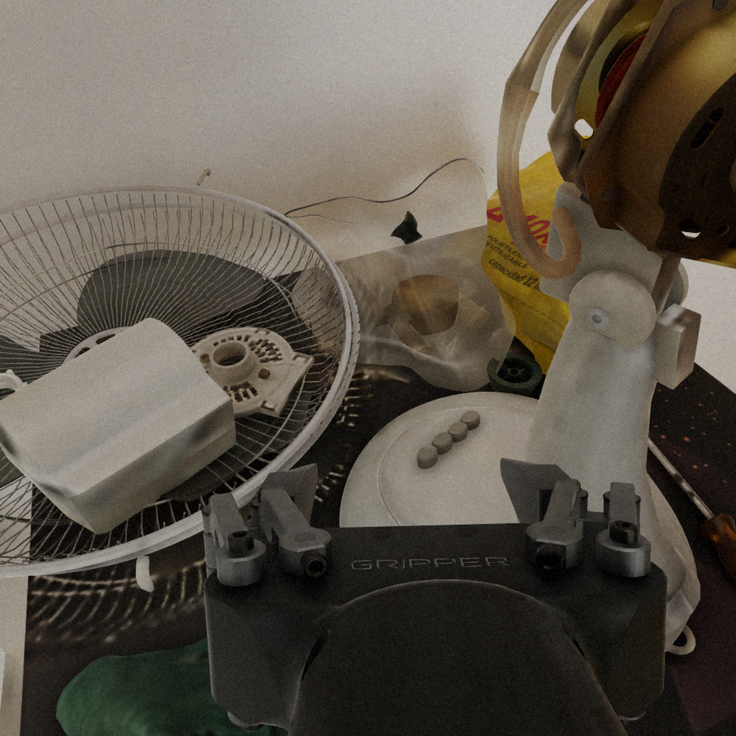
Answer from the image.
Need depth of pixel 601,624 from the camera. No need to be exact. Tell me briefly. Answer: I'd estimate 10 cm.
What's farther from the viewpoint: the white plastic motor housing at 81,423 or the dark blade knob at 528,375? Tell me briefly. Answer: Probably the dark blade knob.
I want to know how far the brown handled screwdriver at 714,525 is from the camera. No need to be exact. Tell me briefly. Answer: About 39 cm.
Could you tell me how far apart the dark blade knob at 528,375 and the beige sleeved cable at 531,75 really are? No need to be exact. Tell me briefly. Answer: Estimated: 37 cm.
Tell me how far it is between the white plastic motor housing at 81,423 and the brown handled screwdriver at 714,525. No need to be exact. Tell me briefly. Answer: The distance is about 42 cm.
Can you tell how far the white vented motor cap at 274,395 is from the camera? No need to be exact. Tell me briefly. Answer: 47 cm, roughly.
Estimate how far the white vented motor cap at 274,395 lies from pixel 154,571 in the physical scene. No need to be exact. Tell me briefly. Answer: ~16 cm
Tell me the distance between the camera and the beige sleeved cable at 531,75. No need to be exact. Tell me briefly. Answer: 18 cm or so.
